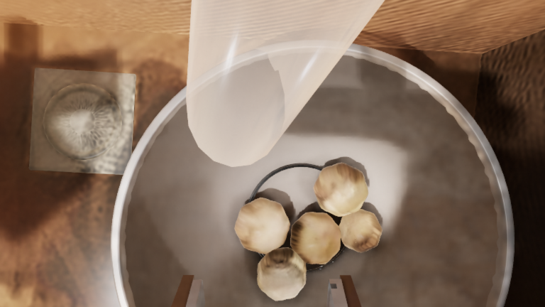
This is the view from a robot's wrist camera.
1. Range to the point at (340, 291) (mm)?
106 mm.
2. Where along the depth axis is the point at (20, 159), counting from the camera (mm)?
325 mm.
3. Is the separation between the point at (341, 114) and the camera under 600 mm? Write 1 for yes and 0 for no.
1
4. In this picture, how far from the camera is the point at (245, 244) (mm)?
300 mm.
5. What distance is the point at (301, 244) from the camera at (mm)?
299 mm.
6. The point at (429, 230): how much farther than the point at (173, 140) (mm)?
39 mm.
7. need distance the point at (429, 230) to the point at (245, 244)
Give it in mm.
161 mm.
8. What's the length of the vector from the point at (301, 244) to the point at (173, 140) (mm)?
141 mm.
